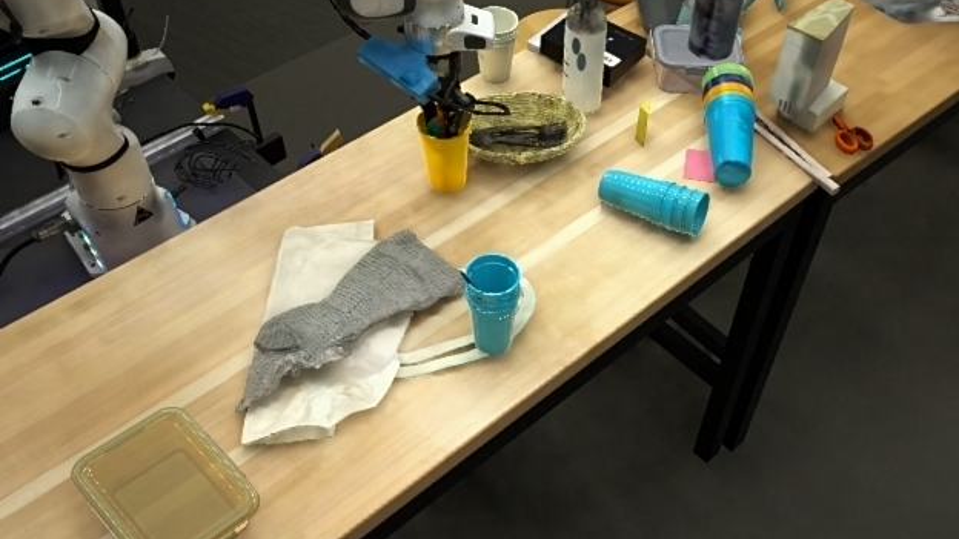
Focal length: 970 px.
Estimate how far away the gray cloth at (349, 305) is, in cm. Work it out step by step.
True size ≈ 32.4 cm
Opposite edges: (252, 361), (439, 256)
Size in the image = sqrt((439 - 252)^2 + (361 - 256)^2) = 214 px
Depth = focal length * true size / size in the image = 970 * 32.4 / 214 = 146.9 cm
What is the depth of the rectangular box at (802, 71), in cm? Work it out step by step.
True size ≈ 20.0 cm
Opposite edges: (787, 116), (826, 1)
Size in the image = sqrt((826 - 787)^2 + (116 - 1)^2) = 121 px
Depth = focal length * true size / size in the image = 970 * 20.0 / 121 = 160.3 cm
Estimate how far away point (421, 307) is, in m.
1.443
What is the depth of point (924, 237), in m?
2.991
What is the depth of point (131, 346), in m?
1.393
